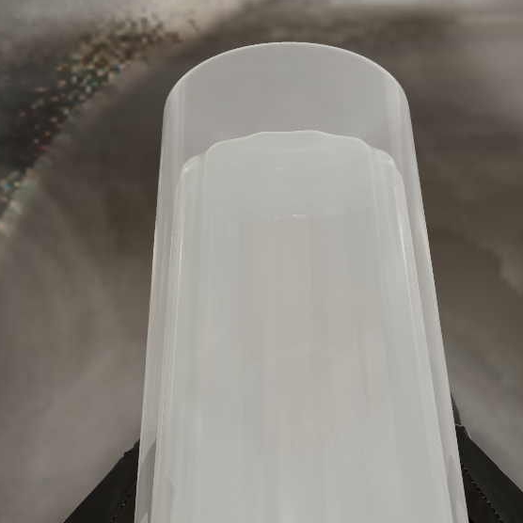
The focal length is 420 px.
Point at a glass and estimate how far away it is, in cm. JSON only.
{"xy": [303, 423], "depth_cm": 5.9}
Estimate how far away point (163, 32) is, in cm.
13.4
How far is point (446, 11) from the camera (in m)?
0.134
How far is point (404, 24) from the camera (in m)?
0.135
